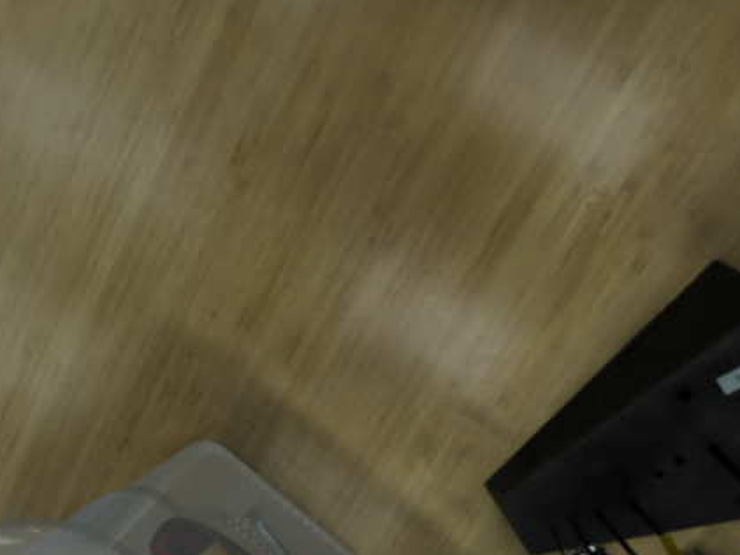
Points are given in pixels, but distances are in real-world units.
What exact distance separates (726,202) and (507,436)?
7.55 inches

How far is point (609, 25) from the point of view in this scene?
251mm

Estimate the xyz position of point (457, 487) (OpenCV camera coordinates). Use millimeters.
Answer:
(60, 140, 295)

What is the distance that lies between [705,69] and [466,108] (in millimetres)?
134

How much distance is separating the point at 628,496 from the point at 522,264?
15.2 centimetres

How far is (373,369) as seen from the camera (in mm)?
288

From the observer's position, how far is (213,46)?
270mm

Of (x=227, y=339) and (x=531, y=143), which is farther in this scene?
(x=227, y=339)

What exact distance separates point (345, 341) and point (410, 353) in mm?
42

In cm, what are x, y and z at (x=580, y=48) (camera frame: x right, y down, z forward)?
(11.9, -12.7, 25.3)

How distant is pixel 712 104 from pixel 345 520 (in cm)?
34.0

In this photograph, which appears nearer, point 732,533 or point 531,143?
point 531,143

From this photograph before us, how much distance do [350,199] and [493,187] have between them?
0.084 metres

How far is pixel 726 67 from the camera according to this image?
24.8 cm

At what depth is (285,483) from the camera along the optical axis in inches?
11.97

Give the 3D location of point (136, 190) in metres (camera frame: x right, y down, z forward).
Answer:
(-0.138, -0.051, 0.285)

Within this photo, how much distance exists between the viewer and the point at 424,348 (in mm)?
284

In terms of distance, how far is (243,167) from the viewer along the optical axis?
278mm

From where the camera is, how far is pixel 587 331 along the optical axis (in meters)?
0.274

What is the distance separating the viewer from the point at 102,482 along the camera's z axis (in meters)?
0.314
